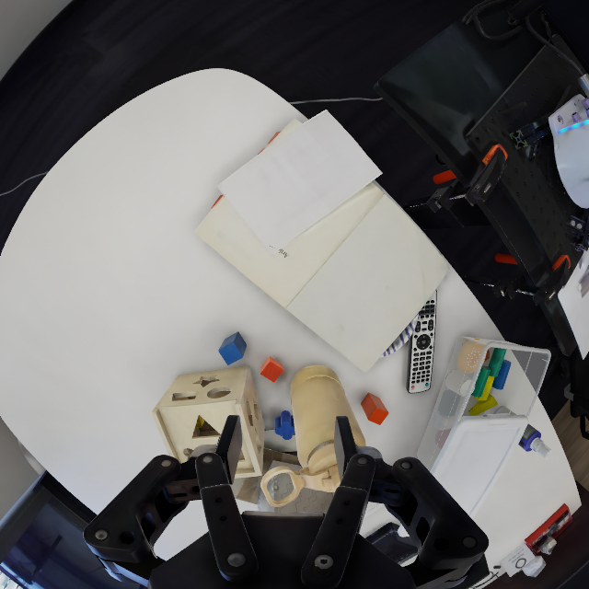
[request] Quick one: fingertip distance to the white paper located at (293,163), in m?
[reply] 0.383 metres
[request] The striped plate located at (398,342): how far in front of the fingers, along the direction the hand points, in m?
[reply] 0.326 metres
[request] What lateral offset separates the cream book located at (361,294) from the gripper's fingertips, in m?
[reply] 0.109 metres to the right
[request] fingertips to the blue block located at (228,346), forward component along the tool axis only, in m?
[reply] 0.287 metres
[request] Would the gripper have to move left or right to meet the striped plate located at (398,342)?
[reply] right
[request] left or right to line up w/ the surface at (432,274)?
[reply] right
